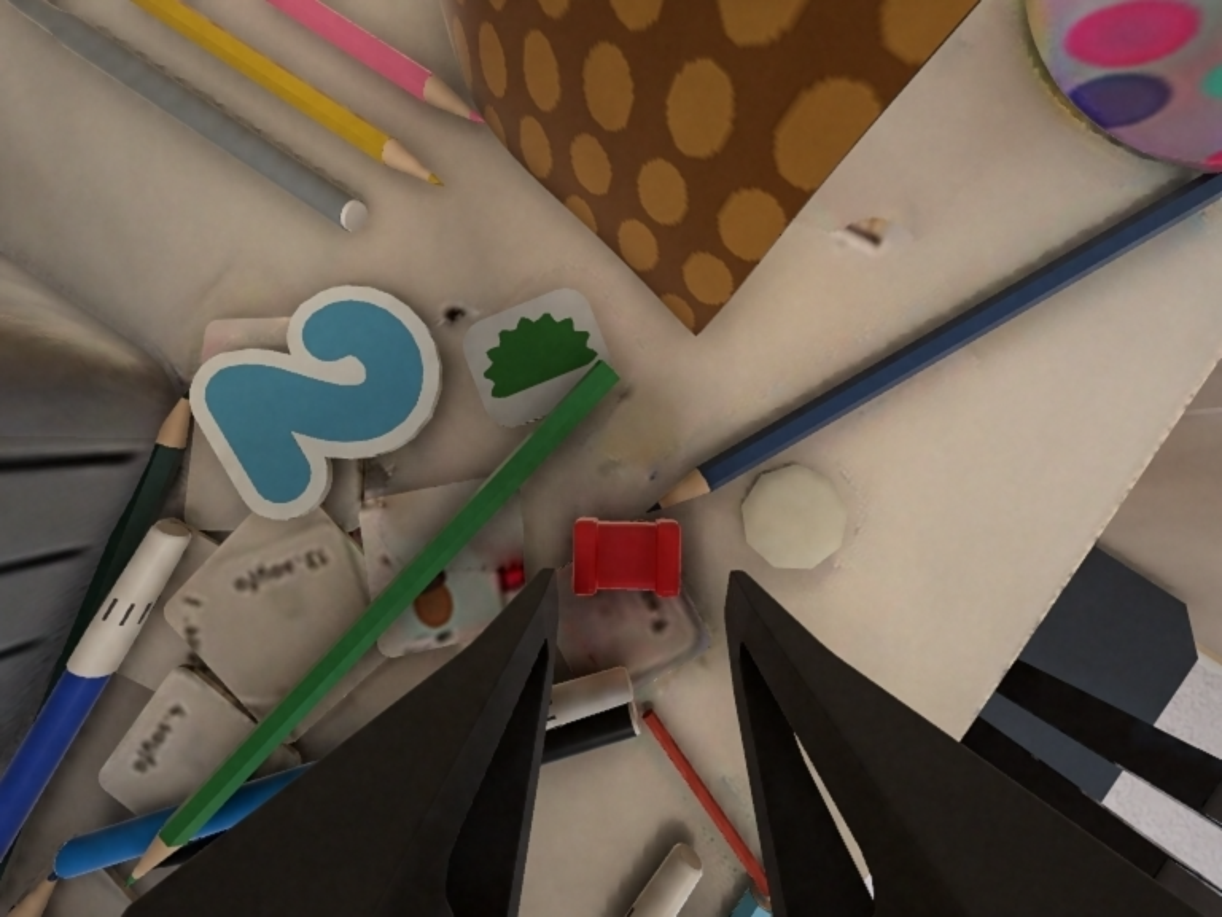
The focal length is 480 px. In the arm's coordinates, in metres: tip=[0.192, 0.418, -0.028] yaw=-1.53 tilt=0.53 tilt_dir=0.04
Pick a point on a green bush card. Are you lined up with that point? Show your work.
Green bush card: pixel (538, 371)
Spot straight below the gripper: (640, 581)
Gap right in the picture ≈ -0.027 m
Gap up in the picture ≈ 0.052 m
Picture right, in the arm's axes = (cos(yaw), sin(yaw)) = (cos(-1.53), sin(-1.53)) = (0.041, -0.999)
Picture up, in the arm's axes = (-sin(yaw), cos(yaw)) = (0.999, 0.041)
Move = gap right × picture right + gap up × picture up = -0.027 × (0.041, -0.999) + 0.052 × (0.999, 0.041) = (0.051, 0.029) m
Goal = tip + move = (0.192, 0.418) + (0.051, 0.029) = (0.243, 0.447) m
Length of the move = √(0.051² + 0.029²) = 0.059 m
Lined up (within 0.02 m)? 0.059 ≥ 0.02, so no
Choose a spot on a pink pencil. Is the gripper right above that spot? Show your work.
Pink pencil: pixel (385, 58)
Spot straight below the gripper: (640, 581)
Gap right in the picture ≈ -0.067 m
Gap up in the picture ≈ 0.134 m
Picture right, in the arm's axes = (cos(yaw), sin(yaw)) = (cos(-1.53), sin(-1.53)) = (0.041, -0.999)
Picture up, in the arm's axes = (-sin(yaw), cos(yaw)) = (0.999, 0.041)
Move = gap right × picture right + gap up × picture up = -0.067 × (0.041, -0.999) + 0.134 × (0.999, 0.041) = (0.131, 0.072) m
Goal = tip + move = (0.192, 0.418) + (0.131, 0.072) = (0.323, 0.490) m
Length of the move = √(0.131² + 0.072²) = 0.149 m
Lined up (within 0.02 m)? 0.149 ≥ 0.02, so no
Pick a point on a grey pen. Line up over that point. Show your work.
Grey pen: pixel (115, 53)
Spot straight below the gripper: (640, 581)
Gap right in the picture ≈ -0.139 m
Gap up in the picture ≈ 0.136 m
Picture right, in the arm's axes = (cos(yaw), sin(yaw)) = (cos(-1.53), sin(-1.53)) = (0.041, -0.999)
Picture up, in the arm's axes = (-sin(yaw), cos(yaw)) = (0.999, 0.041)
Move = gap right × picture right + gap up × picture up = -0.139 × (0.041, -0.999) + 0.136 × (0.999, 0.041) = (0.130, 0.144) m
Goal = tip + move = (0.192, 0.418) + (0.130, 0.144) = (0.322, 0.562) m
Length of the move = √(0.130² + 0.144²) = 0.194 m
Lined up before moving (within 0.02 m)? 0.194 ≥ 0.02, so no
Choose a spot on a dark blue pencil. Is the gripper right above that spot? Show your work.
Dark blue pencil: pixel (1113, 245)
Spot straight below the gripper: (640, 581)
Gap right in the picture ≈ 0.116 m
Gap up in the picture ≈ 0.082 m
Picture right, in the arm's axes = (cos(yaw), sin(yaw)) = (cos(-1.53), sin(-1.53)) = (0.041, -0.999)
Picture up, in the arm's axes = (-sin(yaw), cos(yaw)) = (0.999, 0.041)
Move = gap right × picture right + gap up × picture up = 0.116 × (0.041, -0.999) + 0.082 × (0.999, 0.041) = (0.087, -0.113) m
Goal = tip + move = (0.192, 0.418) + (0.087, -0.113) = (0.279, 0.305) m
Length of the move = √(0.087² + (-0.113)²) = 0.143 m
Lined up (within 0.02 m)? 0.143 ≥ 0.02, so no
